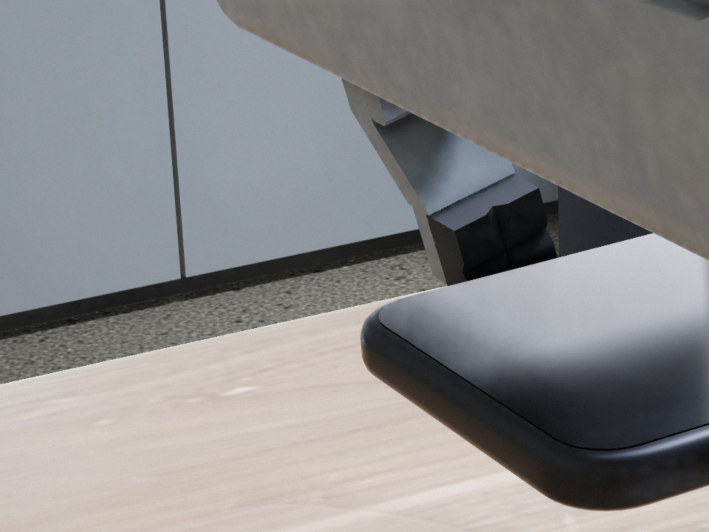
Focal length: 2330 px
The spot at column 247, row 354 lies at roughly 0.586 m from the camera.
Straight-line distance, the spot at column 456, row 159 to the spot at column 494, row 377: 0.059 m.
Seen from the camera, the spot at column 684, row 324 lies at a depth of 0.373 m.
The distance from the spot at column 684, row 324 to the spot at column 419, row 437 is 0.169 m.
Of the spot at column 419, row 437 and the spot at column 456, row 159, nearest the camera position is the spot at column 456, row 159.
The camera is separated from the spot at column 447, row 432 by 0.537 m.
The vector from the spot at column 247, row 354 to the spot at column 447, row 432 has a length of 0.071 m.
